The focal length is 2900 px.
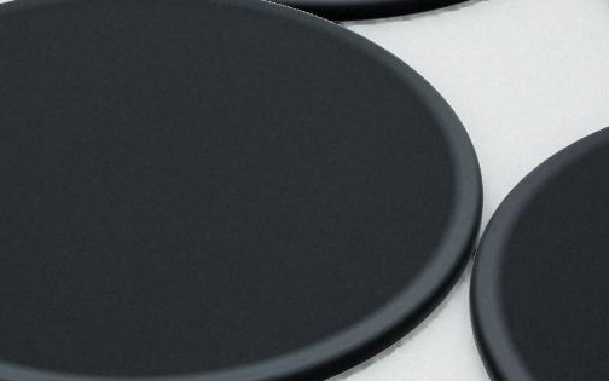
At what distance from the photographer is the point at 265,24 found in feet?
1.66

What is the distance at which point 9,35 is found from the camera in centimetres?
50.2

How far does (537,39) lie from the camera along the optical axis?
20.21 inches

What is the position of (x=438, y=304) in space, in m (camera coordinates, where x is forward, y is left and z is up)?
(0.449, -0.021, -0.018)

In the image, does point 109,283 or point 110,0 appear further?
point 110,0

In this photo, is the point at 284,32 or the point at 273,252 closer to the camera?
the point at 273,252

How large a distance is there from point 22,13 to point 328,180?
0.234 ft

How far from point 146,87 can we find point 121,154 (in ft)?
0.06

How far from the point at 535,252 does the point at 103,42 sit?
0.298 ft

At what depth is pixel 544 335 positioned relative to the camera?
0.44 meters

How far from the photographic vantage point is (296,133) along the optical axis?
0.48 m

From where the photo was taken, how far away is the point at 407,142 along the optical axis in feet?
1.57

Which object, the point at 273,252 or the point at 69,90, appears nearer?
the point at 273,252

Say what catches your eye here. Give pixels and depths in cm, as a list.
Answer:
- black coaster [276,197]: 46.6 cm

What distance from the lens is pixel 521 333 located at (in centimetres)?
44.0

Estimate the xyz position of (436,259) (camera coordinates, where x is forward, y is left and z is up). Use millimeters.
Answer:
(454, -21, -11)

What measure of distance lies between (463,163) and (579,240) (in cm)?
2.6

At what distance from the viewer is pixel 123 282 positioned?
1.468ft
